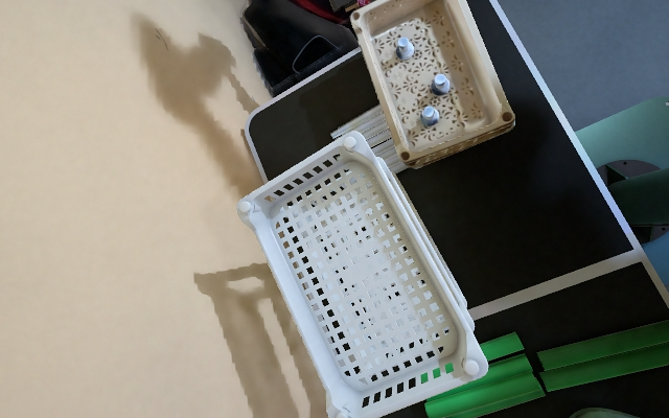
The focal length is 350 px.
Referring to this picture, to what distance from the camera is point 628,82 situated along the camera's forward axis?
1.246 meters

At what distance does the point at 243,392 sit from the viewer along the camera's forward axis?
0.484 metres

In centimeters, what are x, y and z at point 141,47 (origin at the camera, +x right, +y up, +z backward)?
(-34.3, 28.8, -62.0)

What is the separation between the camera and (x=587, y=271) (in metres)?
0.613

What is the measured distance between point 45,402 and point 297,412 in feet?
1.280

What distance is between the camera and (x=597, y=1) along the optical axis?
4.228 ft

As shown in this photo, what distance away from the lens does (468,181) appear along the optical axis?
680 mm

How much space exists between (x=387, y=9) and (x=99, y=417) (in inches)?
27.86

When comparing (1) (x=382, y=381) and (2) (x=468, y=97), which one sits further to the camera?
(2) (x=468, y=97)

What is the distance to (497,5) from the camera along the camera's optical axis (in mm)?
682

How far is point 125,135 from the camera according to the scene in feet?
1.607

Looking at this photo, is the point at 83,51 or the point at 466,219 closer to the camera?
the point at 83,51

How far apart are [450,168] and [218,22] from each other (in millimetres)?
843

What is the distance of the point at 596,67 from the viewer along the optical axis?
4.193 feet

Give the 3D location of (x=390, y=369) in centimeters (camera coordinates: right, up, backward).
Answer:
(6.2, -17.9, -38.9)

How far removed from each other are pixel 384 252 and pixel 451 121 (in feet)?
1.132

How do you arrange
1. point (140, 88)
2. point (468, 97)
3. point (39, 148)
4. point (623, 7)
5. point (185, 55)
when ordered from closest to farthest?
point (39, 148)
point (140, 88)
point (468, 97)
point (185, 55)
point (623, 7)

